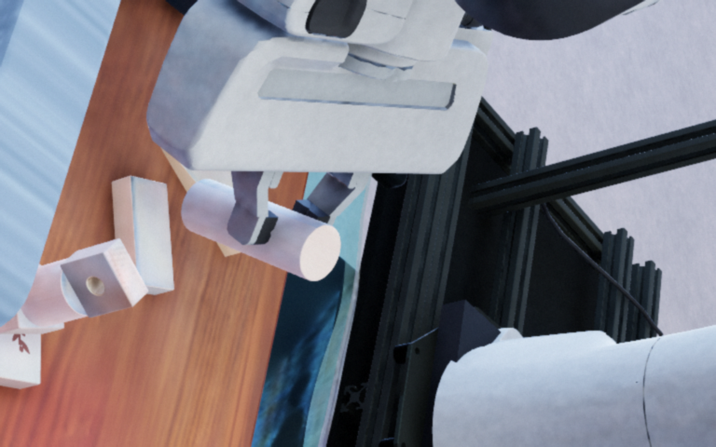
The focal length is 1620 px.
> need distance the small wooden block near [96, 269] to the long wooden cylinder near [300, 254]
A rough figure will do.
4 in
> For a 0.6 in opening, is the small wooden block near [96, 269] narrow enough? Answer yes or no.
No
